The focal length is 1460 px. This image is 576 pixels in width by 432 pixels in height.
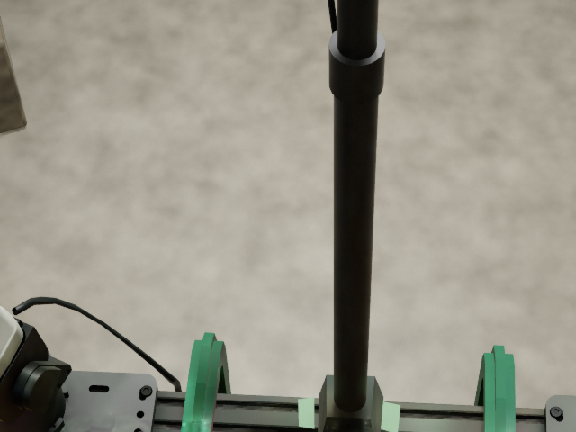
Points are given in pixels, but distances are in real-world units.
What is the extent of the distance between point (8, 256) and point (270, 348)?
417 millimetres

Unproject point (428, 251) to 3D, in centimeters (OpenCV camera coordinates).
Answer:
(20.5, 5.2, 213.3)

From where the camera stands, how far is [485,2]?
240.9cm

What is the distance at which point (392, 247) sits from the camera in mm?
2139

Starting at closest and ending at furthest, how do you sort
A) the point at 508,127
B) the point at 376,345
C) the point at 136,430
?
the point at 136,430, the point at 376,345, the point at 508,127

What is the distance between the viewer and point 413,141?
7.377ft

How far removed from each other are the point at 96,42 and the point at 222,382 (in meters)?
1.270

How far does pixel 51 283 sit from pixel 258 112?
42.8 centimetres

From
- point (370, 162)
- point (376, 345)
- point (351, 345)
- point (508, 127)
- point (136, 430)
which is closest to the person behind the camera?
point (370, 162)

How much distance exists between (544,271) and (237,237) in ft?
1.473

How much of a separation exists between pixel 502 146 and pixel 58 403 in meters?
1.262

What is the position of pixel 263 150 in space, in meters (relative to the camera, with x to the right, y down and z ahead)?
(-0.038, -0.100, 2.246)

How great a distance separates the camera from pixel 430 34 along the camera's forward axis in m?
2.372

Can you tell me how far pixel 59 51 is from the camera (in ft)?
7.779

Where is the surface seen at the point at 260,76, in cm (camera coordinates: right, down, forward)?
(-4.4, -22.1, 233.0)

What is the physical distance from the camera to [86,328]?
81.63 inches

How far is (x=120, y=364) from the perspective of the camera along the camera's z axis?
80.28 inches

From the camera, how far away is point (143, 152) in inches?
88.58

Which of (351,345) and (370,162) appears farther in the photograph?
(351,345)

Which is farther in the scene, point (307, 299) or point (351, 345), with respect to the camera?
point (307, 299)

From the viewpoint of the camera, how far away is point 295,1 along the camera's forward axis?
95.31 inches

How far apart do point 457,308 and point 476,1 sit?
1.943 ft

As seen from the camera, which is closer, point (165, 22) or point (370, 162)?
point (370, 162)
